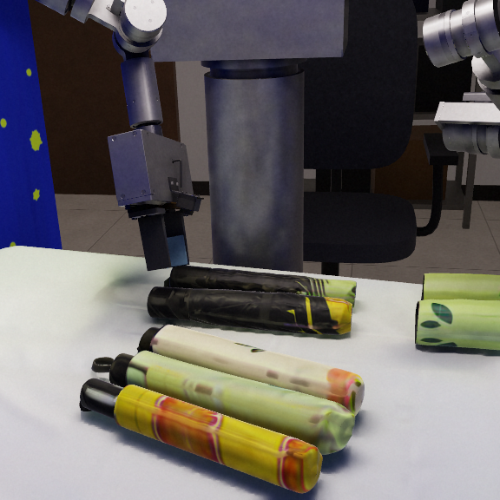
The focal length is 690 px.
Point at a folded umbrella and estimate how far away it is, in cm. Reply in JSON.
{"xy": [277, 307], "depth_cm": 86.0}
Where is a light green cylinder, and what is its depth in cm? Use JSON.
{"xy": [495, 315], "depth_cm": 78.3}
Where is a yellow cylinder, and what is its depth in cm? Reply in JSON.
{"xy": [145, 419], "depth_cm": 66.4}
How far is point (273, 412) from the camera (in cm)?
64.3
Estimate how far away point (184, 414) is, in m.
0.649
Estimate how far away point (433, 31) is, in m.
0.681
